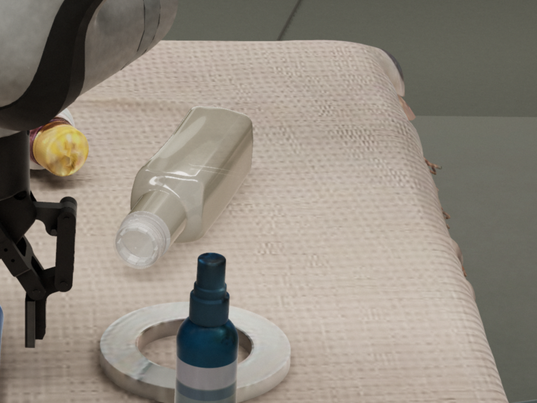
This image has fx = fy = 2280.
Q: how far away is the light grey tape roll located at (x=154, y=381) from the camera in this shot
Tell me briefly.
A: Roughly 1.54 m.
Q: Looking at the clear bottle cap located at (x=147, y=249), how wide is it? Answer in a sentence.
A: I'd estimate 0.04 m.
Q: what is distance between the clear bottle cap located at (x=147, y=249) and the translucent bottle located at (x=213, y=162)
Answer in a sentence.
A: I'd say 0.11 m.
